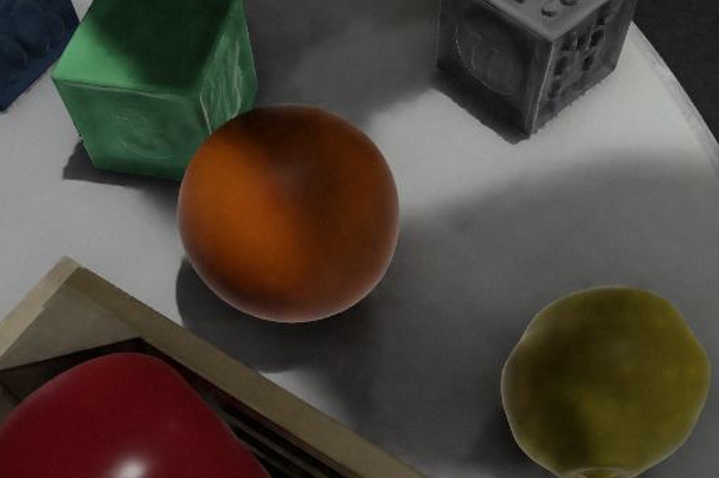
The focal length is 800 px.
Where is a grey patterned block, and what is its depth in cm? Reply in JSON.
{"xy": [502, 29], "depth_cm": 29.6}
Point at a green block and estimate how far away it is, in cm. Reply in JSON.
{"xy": [128, 82], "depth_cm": 27.4}
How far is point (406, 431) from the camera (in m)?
0.25
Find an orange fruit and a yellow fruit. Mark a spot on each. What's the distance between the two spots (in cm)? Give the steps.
Orange fruit: pixel (312, 241), depth ≈ 22.8 cm
Yellow fruit: pixel (579, 368), depth ≈ 21.0 cm
Offset across the image ≈ 7.8 cm
Depth offset = 22.8 - 21.0 = 1.8 cm
Total distance = √(offset across the image² + depth offset²) = √(7.8² + 1.8²) = 8.0 cm
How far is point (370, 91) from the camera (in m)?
0.34
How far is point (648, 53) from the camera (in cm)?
34.7
